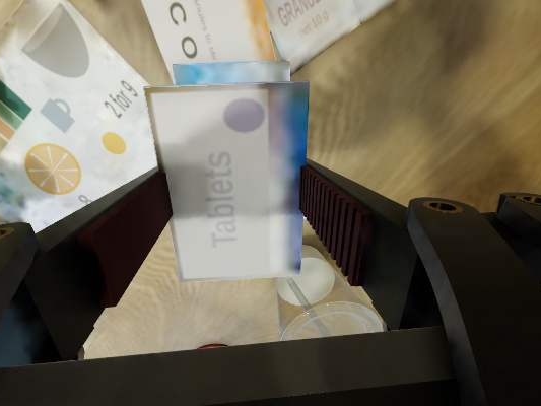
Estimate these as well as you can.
If I drew a straight line from the spot at pixel (387, 201) to the flat box at (220, 164), how long would it be in cm?
About 7.0 cm
If I drew a straight line from the spot at pixel (260, 174) to the spot at pixel (274, 24), how long would it be in cm?
About 16.5 cm
If I drew a straight line from the spot at pixel (1, 156) to the spot at pixel (204, 104), how long would it be in cm?
About 25.2 cm
If I drew a straight line from the spot at pixel (154, 8) to the spot at pixel (313, 200), how long would it be in cm?
About 16.5 cm
